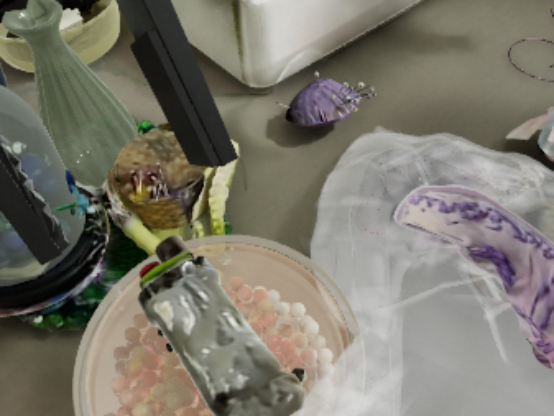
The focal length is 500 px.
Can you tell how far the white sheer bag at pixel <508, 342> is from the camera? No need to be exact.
19 cm
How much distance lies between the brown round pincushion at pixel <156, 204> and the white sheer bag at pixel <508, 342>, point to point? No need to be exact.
19 cm
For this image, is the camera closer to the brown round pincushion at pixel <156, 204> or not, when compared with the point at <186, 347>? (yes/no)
No
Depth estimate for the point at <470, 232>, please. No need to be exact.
24 cm
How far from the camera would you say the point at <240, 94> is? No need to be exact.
40 cm
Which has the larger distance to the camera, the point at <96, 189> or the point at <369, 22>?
The point at <369, 22>
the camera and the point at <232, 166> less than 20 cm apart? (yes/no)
No
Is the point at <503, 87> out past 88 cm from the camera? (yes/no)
No
